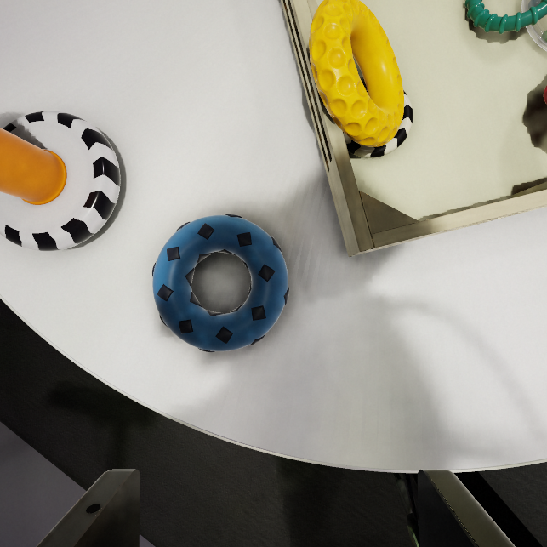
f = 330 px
Between the dimpled ring @ x=356, y=29 and the toy @ x=65, y=192, the distance is 22 cm.
The distance separating the blue ring @ x=175, y=273 and point x=367, y=128 is roughly 15 cm.
For the dimpled ring @ x=356, y=29 versus point x=87, y=401, the deeper object is point x=87, y=401.
